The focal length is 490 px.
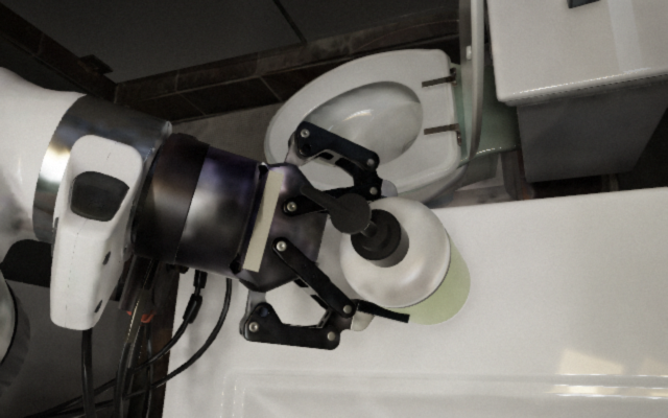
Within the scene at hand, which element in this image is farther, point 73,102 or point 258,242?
point 258,242

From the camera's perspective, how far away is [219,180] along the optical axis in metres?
0.274

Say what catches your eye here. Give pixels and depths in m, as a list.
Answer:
- toilet seat [446, 151]: 0.979 m
- toilet lid [472, 48]: 0.654 m
- soap bottle [429, 269]: 0.277 m

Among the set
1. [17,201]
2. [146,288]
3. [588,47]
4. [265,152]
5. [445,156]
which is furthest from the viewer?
[265,152]

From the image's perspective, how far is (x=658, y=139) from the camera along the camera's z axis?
2.584ft

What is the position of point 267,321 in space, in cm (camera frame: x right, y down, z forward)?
(-3.9, 6.6, 29.1)

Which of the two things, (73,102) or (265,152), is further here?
(265,152)

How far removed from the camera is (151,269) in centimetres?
28.6

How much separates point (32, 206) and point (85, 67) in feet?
5.206

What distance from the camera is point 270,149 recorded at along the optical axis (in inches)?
45.28

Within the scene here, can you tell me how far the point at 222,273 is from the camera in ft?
0.964

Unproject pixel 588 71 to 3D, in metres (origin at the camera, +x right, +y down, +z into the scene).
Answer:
(0.268, -0.145, 0.521)

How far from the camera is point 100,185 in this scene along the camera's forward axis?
9.19 inches

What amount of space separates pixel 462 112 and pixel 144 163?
2.802 feet

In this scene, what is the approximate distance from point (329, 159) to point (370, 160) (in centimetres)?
3.0

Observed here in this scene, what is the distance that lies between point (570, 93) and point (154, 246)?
1.570 ft

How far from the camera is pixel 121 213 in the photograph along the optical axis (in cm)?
22.6

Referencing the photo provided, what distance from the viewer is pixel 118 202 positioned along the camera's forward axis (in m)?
0.229
